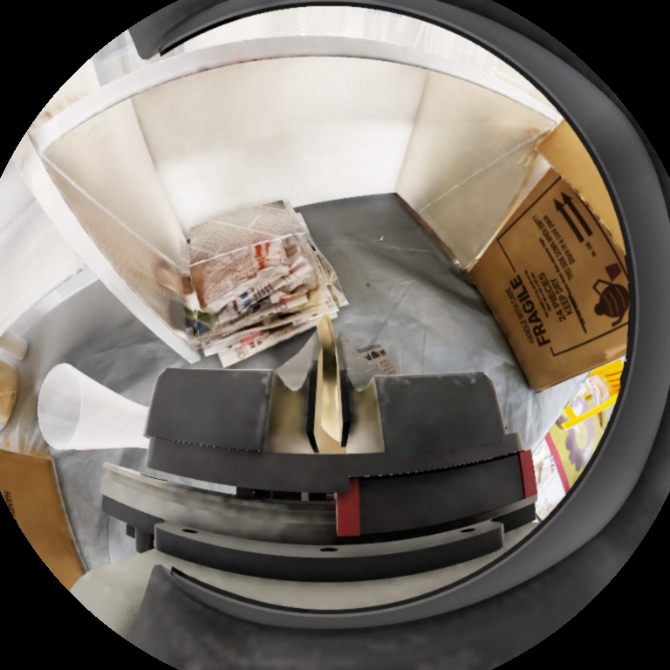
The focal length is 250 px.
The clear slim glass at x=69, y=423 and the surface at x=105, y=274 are 13.2 centimeters apart.
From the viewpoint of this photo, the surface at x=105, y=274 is 11.4 centimeters away.
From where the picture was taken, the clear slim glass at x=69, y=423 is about 11.7 centimeters away.
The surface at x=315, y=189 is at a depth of 37.7 centimeters.
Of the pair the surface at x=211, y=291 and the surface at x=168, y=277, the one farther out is the surface at x=211, y=291.
